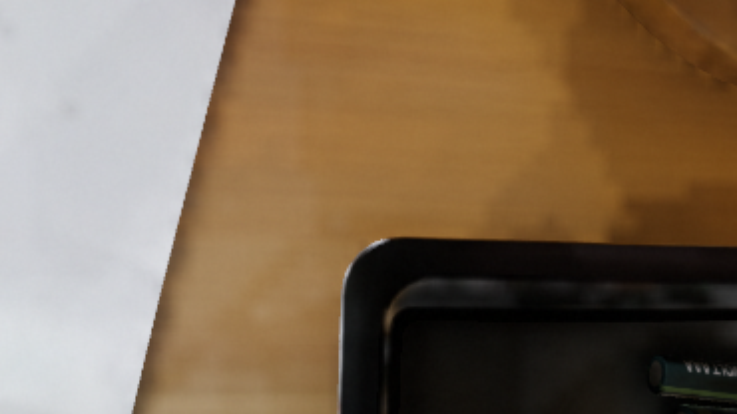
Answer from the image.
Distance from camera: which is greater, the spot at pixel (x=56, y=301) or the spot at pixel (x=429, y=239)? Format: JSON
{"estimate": "spot at pixel (x=56, y=301)"}

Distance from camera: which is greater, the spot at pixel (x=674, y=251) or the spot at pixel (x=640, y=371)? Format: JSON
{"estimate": "spot at pixel (x=640, y=371)"}

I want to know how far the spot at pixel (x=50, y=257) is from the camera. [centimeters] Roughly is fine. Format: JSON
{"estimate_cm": 19}

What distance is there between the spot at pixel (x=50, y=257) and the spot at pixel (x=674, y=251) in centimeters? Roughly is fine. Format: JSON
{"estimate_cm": 15}

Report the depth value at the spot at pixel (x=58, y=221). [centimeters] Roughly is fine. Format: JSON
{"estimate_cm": 19}

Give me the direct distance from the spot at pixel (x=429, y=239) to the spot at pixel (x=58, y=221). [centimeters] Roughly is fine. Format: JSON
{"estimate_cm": 11}

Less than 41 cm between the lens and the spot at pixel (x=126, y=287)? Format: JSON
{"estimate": true}

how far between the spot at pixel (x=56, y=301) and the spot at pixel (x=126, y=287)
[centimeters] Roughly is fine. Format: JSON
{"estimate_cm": 2}

